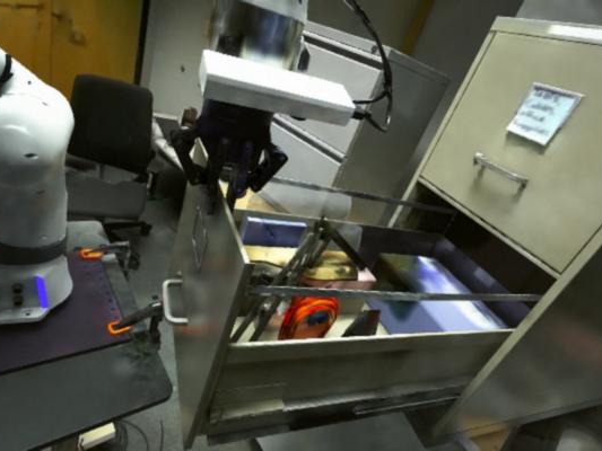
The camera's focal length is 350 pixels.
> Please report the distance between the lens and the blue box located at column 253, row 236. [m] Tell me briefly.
0.677 metres, roughly.
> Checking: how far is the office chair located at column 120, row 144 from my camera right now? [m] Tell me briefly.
Looks like 1.976 metres.
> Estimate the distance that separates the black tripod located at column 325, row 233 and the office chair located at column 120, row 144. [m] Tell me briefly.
~1.752 metres
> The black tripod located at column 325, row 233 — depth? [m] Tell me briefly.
Around 0.682 metres.
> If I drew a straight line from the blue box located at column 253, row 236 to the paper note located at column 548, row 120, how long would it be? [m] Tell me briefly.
Roughly 0.534 metres.
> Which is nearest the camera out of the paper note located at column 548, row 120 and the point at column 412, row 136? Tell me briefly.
The paper note located at column 548, row 120 is in front.
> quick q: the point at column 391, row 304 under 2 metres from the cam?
yes
